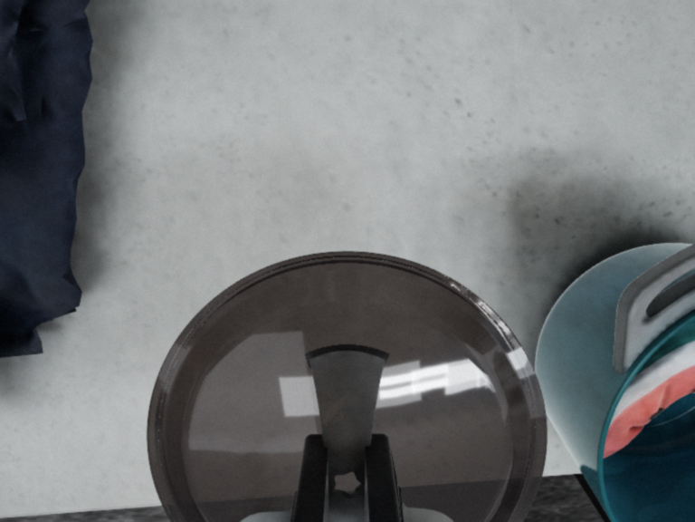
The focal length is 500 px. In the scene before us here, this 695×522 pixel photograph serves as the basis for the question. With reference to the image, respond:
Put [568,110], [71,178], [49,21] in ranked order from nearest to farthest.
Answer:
[49,21] < [71,178] < [568,110]

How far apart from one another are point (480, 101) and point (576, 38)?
1.83 inches

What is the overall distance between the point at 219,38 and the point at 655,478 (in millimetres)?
276

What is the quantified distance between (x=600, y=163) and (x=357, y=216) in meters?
0.110

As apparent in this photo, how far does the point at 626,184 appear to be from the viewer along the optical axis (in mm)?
223

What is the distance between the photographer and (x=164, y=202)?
0.758 ft

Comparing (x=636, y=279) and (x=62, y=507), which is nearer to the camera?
(x=636, y=279)

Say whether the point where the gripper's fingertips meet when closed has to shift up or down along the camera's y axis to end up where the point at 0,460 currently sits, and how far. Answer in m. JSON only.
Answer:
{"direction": "down", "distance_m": 0.050}

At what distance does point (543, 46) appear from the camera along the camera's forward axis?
0.211 meters

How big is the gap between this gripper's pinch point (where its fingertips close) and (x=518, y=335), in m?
0.136

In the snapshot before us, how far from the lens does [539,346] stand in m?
0.224

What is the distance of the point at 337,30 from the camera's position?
0.696 ft

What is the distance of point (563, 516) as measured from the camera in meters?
1.270

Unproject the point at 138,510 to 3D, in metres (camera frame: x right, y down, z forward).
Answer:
(-0.545, 0.649, 1.302)

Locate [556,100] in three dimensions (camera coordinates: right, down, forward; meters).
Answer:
(0.090, -0.069, 0.216)

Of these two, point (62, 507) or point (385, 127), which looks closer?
point (385, 127)

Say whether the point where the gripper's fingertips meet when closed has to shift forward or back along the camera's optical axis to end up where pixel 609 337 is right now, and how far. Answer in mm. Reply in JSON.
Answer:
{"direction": "forward", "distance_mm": 41}

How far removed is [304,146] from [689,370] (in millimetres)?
176

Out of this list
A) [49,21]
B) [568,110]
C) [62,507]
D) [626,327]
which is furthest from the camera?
[62,507]

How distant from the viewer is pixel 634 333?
154 mm

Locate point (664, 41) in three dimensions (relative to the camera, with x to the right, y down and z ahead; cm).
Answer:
(13.3, -9.2, 21.0)

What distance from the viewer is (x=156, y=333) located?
0.806 ft

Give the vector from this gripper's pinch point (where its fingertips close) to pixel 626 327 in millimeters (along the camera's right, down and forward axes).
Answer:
(86, -35, 19)

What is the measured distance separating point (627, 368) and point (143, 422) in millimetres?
223

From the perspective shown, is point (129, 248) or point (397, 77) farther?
point (129, 248)

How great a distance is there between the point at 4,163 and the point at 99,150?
0.144ft

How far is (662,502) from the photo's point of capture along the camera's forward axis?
0.213 meters
